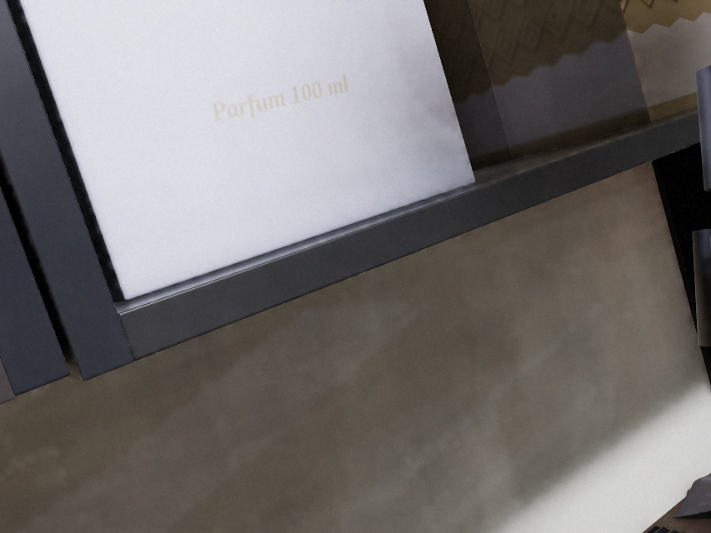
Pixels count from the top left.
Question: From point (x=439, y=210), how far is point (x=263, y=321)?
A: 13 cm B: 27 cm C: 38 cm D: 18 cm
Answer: B

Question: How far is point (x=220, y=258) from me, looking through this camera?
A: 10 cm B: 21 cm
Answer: B

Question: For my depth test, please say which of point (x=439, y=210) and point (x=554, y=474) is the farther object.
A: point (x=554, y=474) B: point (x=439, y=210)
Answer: A

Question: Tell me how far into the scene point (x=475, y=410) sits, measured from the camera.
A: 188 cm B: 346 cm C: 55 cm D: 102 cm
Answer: C

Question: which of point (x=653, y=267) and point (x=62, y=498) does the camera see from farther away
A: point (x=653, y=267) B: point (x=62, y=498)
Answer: A

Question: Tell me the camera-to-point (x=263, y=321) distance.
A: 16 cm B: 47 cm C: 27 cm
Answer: B

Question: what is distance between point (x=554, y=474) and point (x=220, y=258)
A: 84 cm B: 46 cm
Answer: B

